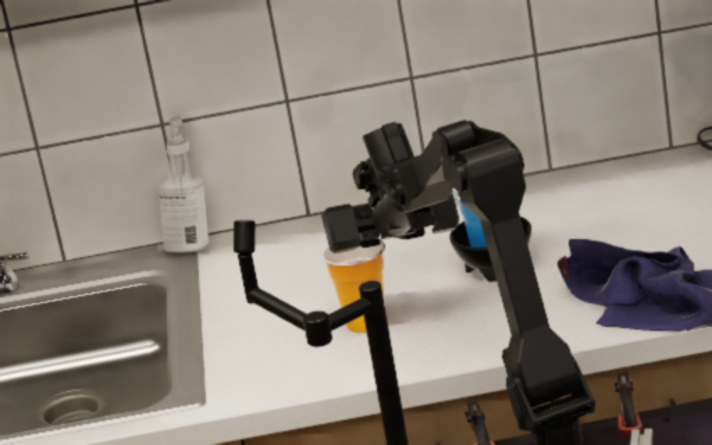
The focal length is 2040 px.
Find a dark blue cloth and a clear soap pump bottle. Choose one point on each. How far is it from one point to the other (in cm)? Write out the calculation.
Dark blue cloth: pixel (647, 278), depth ~ 283.8 cm
Clear soap pump bottle: pixel (181, 180), depth ~ 322.2 cm
Offset across the image ~ 69.7 cm
Depth offset = 322.2 - 283.8 = 38.4 cm
Straight-line distance = sqrt(offset across the image**2 + depth offset**2) = sqrt(69.7**2 + 38.4**2) = 79.6 cm
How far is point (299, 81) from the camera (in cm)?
324.0
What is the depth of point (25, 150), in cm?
324.2
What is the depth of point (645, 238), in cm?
305.3
